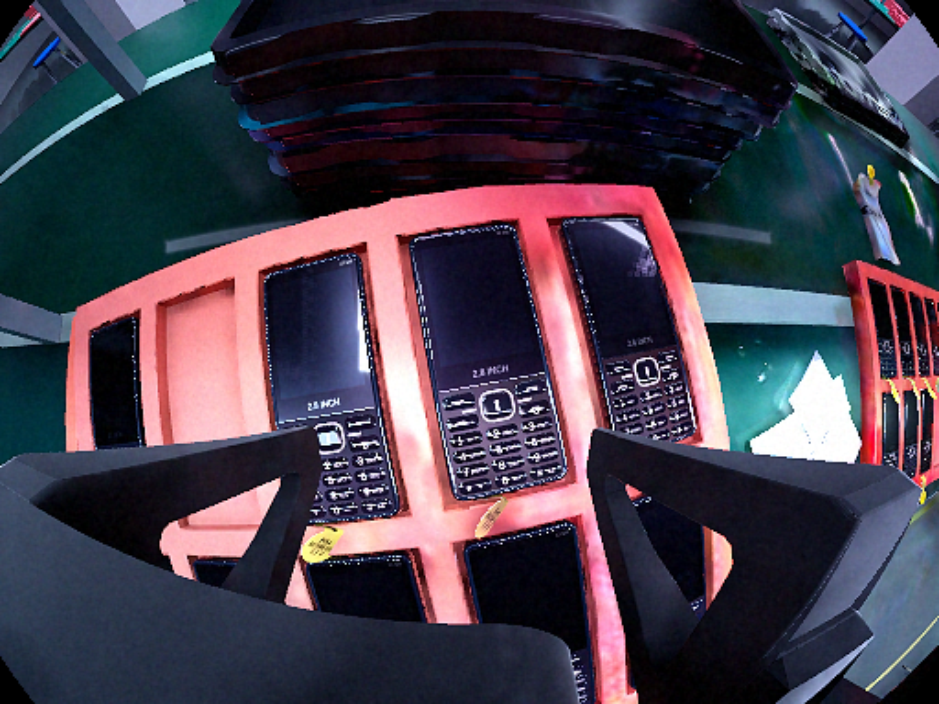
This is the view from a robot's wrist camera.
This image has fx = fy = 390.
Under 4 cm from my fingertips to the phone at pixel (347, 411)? No
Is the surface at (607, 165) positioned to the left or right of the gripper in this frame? Right!
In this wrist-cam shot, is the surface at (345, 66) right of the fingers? No
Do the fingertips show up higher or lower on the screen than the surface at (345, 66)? In the image, the fingertips appear lower than the surface at (345, 66).
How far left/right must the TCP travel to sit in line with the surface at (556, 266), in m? 0.048 m to the right.
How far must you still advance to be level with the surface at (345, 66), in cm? Roughly 12.6 cm.
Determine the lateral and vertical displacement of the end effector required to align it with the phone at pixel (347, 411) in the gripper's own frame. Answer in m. Shift 0.051 m to the left and 0.020 m down.
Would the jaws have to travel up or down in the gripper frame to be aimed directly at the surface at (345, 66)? In gripper coordinates, the vertical direction toward the surface at (345, 66) is up.
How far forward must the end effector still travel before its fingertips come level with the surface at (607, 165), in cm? The surface at (607, 165): 21.0 cm.
